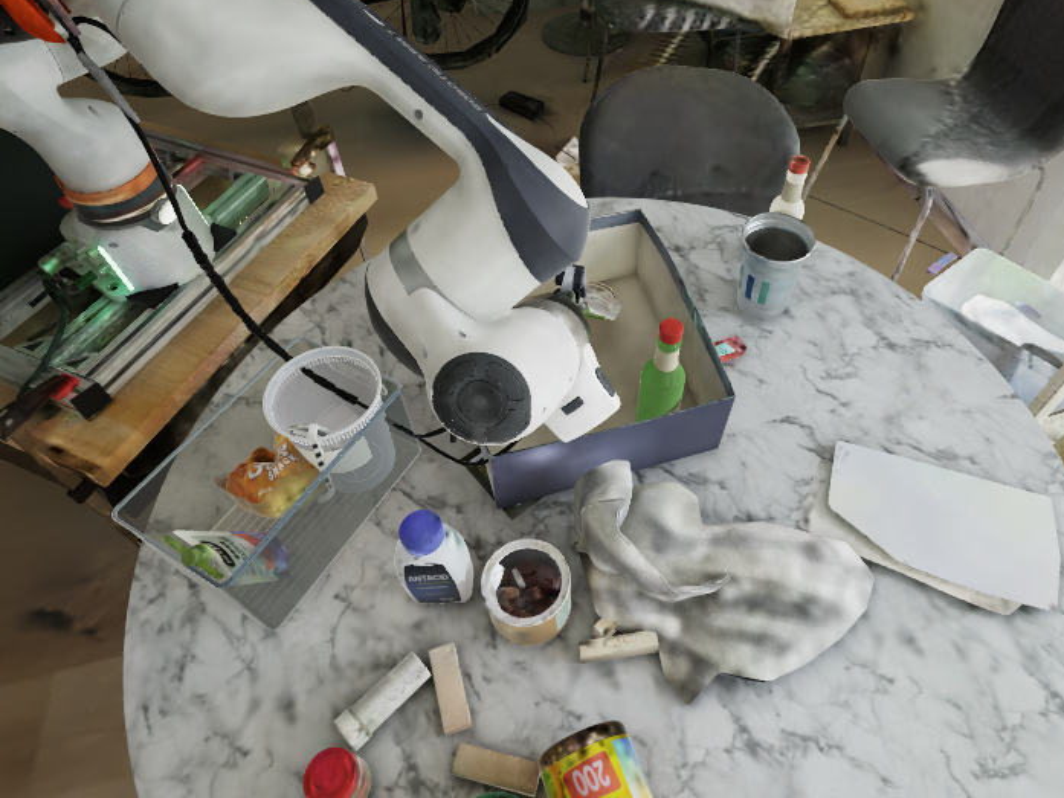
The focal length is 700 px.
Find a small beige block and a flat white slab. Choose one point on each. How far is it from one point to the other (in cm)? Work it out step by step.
Small beige block: at (449, 698), depth: about 64.8 cm
Flat white slab: at (910, 508), depth: about 76.6 cm
Difference across the image: about 50.4 cm
Depth difference = 76.6 - 64.8 = 11.8 cm
Distance = sqrt(difference across the image^2 + depth difference^2) = sqrt(50.4^2 + 11.8^2) = 51.8 cm
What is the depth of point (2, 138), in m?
1.264
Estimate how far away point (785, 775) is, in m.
0.619
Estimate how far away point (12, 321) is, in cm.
98.2
